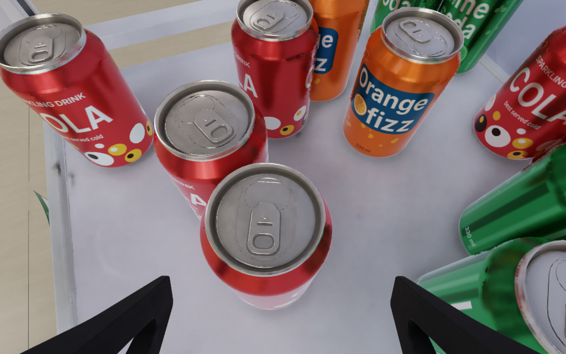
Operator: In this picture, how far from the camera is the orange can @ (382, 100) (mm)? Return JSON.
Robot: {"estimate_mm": 213}
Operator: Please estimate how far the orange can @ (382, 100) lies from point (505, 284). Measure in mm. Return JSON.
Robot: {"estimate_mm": 137}
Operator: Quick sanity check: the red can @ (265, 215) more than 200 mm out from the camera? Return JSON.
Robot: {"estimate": false}
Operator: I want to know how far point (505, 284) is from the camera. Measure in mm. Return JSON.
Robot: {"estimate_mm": 124}
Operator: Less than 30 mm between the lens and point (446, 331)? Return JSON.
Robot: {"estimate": false}
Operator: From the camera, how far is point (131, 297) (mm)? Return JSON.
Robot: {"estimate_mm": 88}
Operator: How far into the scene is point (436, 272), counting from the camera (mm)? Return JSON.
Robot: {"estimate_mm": 188}
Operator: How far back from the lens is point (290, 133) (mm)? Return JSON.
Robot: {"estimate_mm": 276}
